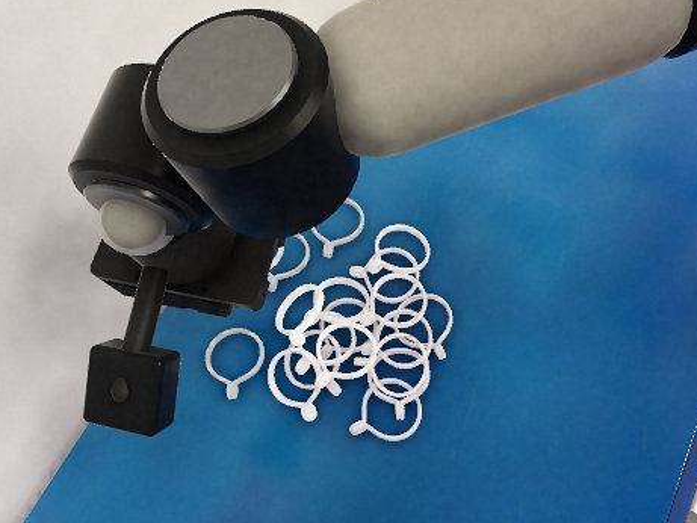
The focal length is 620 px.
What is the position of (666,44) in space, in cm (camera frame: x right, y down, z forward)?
(10.8, -7.4, 20.4)

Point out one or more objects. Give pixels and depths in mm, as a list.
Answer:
- closed white ring [322,378]: 429 mm
- white plastic ring [218,337]: 481 mm

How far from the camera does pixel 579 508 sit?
402 millimetres

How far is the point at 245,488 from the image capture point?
17.35 inches

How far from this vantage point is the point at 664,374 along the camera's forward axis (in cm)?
42.7

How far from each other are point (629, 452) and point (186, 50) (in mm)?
378

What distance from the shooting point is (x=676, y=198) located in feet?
1.556

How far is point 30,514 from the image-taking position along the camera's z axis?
457 mm

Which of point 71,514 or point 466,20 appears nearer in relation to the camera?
point 466,20

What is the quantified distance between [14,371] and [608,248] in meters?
0.424

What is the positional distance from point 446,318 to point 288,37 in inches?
12.15

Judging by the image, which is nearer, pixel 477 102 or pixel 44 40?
pixel 477 102

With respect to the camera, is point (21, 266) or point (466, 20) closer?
point (466, 20)

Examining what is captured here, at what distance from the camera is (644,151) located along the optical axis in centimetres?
49.3

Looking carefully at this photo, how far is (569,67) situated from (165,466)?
391 mm

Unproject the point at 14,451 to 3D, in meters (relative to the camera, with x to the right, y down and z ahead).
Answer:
(-0.224, 0.127, 0.425)

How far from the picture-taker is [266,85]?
19.0cm

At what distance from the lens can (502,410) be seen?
43.5 cm
